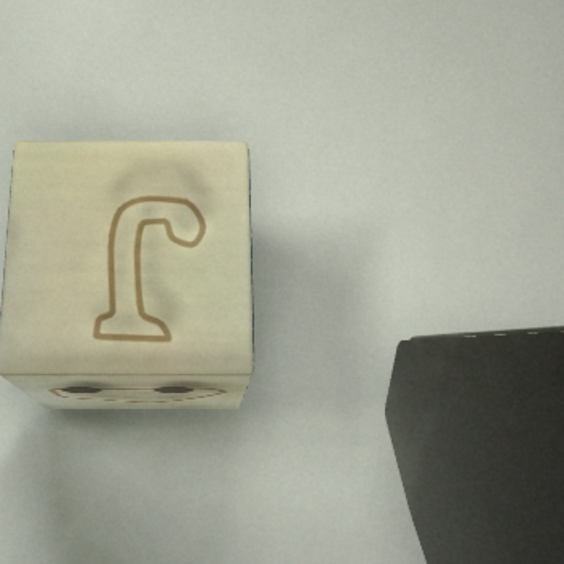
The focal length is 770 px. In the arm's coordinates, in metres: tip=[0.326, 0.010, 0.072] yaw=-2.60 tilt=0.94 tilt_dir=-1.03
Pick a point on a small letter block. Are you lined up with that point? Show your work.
Small letter block: pixel (104, 243)
Spot straight below the gripper: (133, 405)
Error right in the picture ≈ -0.002 m
Error up in the picture ≈ 0.014 m
Picture right, in the arm's axes = (cos(yaw), sin(yaw)) = (cos(-2.60), sin(-2.60)) = (-0.857, -0.516)
Picture up, in the arm's axes = (-sin(yaw), cos(yaw)) = (0.516, -0.857)
Move = error right · picture right + error up · picture up = -0.002 · (-0.857, -0.516) + 0.014 · (0.516, -0.857) = (0.009, -0.011) m
Target = tip + move = (0.326, 0.010) + (0.009, -0.011) = (0.335, -0.001) m
Distance to move = √(0.009² + (-0.011)²) = 0.014 m
Lined up (within 0.02 m)? 0.014 < 0.02, so yes
